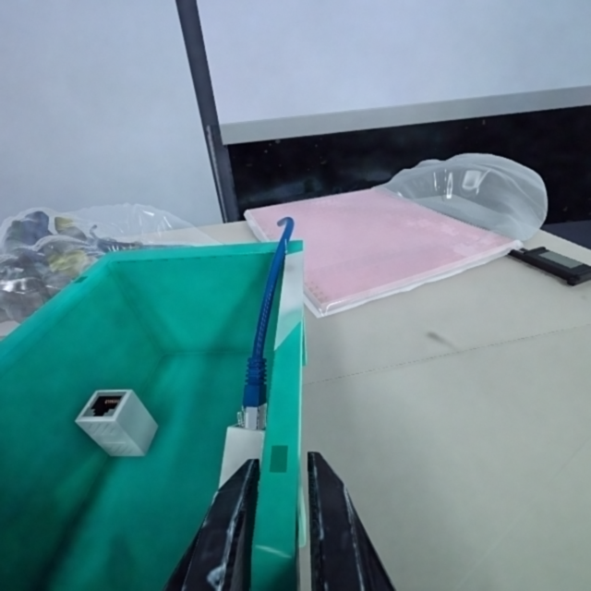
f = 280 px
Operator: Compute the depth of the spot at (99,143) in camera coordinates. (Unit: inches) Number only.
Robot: 23.8
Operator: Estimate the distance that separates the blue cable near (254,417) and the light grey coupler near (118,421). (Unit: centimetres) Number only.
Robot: 6.4
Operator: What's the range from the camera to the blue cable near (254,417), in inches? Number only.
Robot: 4.7
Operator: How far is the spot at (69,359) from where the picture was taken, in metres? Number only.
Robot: 0.131
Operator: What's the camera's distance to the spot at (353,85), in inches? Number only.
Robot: 24.9
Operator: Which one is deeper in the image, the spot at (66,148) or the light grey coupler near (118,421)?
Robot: spot at (66,148)
